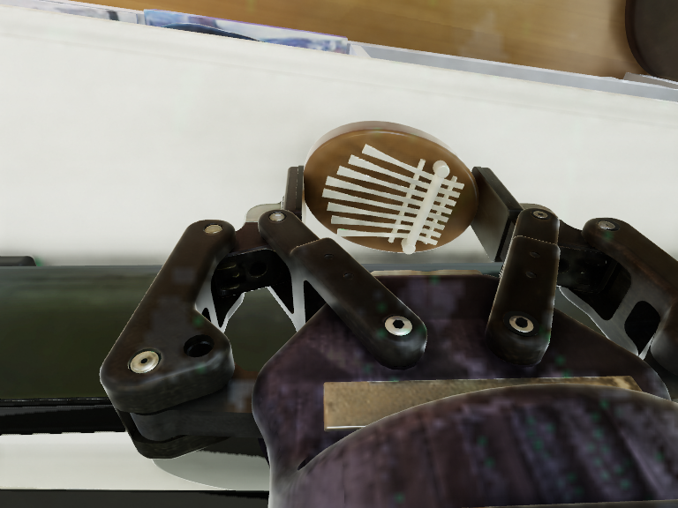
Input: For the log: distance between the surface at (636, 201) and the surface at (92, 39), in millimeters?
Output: 279 mm
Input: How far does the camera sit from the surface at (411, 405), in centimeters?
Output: 7.3 cm
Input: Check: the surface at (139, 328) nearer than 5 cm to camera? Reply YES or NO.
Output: NO
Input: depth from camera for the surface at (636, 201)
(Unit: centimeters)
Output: 22.0 cm
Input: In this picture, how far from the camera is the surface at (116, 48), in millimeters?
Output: 173 mm
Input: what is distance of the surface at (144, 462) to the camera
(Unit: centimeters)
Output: 32.9 cm
